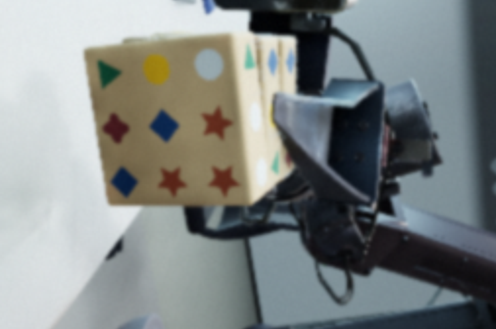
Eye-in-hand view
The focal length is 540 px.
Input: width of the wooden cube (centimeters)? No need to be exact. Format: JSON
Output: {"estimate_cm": 6}
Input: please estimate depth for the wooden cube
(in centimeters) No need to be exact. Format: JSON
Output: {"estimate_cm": 18}
